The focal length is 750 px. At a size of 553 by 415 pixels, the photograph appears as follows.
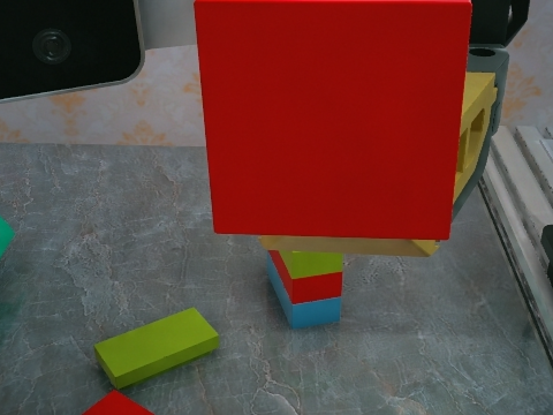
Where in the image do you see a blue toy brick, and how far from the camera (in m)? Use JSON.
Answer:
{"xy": [315, 308], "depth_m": 0.461}

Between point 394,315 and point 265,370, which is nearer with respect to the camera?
point 265,370

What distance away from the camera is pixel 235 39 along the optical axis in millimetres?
88

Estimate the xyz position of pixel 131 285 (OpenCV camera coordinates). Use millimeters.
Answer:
(-96, 52, 505)

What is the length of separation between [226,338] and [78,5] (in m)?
0.31

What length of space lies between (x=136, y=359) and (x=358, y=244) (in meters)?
0.32

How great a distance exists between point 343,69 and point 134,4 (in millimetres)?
100

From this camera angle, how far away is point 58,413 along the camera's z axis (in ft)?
1.33

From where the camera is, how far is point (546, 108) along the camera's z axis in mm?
725

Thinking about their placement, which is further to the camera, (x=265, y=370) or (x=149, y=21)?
(x=265, y=370)

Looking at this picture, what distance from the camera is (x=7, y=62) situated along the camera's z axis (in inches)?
6.75

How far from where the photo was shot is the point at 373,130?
0.301 ft

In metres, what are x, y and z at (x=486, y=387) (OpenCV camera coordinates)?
(0.119, 0.102, 0.421)

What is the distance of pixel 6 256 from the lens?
1.754 ft

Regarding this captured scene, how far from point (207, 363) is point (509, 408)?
172 millimetres

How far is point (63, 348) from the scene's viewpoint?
0.45 metres

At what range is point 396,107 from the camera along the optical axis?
0.295ft

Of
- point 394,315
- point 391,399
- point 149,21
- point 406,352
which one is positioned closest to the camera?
point 149,21
